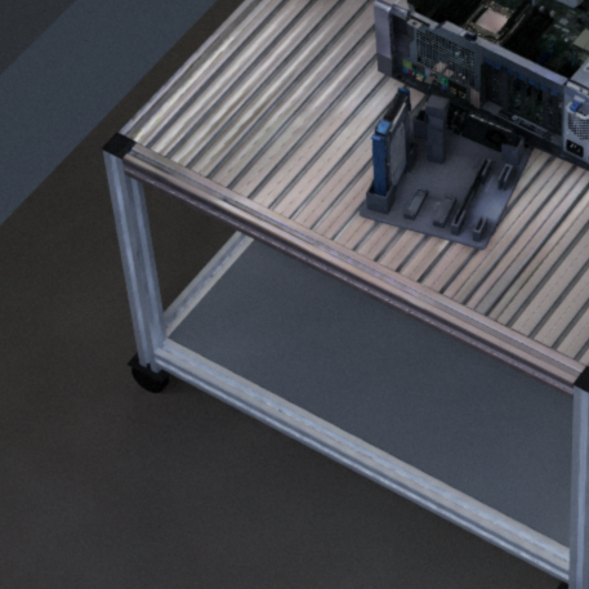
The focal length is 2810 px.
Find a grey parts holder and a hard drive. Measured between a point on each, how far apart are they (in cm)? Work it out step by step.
Grey parts holder: at (434, 199), depth ~ 439.5 cm
Hard drive: at (389, 161), depth ~ 432.2 cm
Offset in the image plane ~ 8.9 cm
Depth offset = 439.5 - 432.2 = 7.3 cm
Total distance = sqrt(offset in the image plane**2 + depth offset**2) = sqrt(8.9**2 + 7.3**2) = 11.5 cm
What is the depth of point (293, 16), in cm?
466.3
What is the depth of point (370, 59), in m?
4.598
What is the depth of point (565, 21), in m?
4.614
